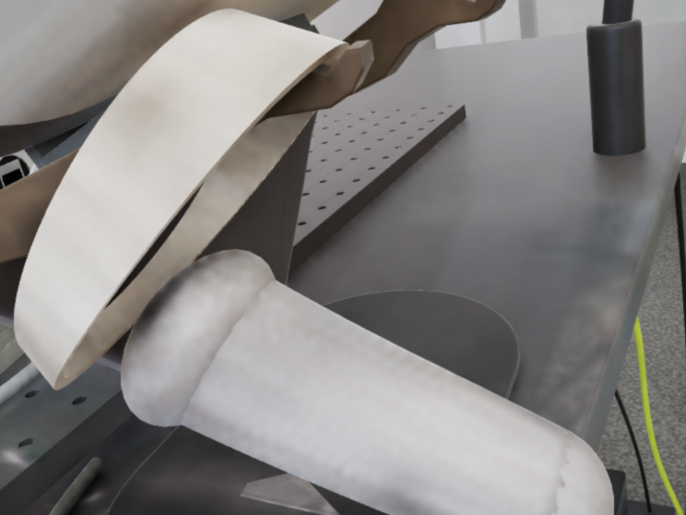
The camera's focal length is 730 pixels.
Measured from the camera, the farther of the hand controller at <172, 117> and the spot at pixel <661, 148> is the spot at pixel <661, 148>.
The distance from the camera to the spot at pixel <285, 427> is 156 mm.
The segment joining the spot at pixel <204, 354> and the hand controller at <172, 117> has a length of 57 mm.
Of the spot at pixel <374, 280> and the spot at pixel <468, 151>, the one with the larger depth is the spot at pixel <468, 151>.
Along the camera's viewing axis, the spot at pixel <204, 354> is 156 mm out.
